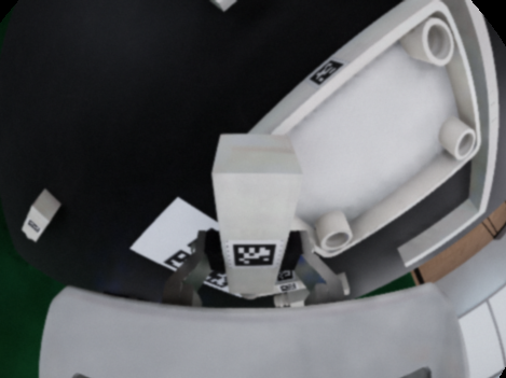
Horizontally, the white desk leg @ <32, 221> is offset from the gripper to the left.
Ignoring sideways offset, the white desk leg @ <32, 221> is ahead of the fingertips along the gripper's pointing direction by 3 centimeters.
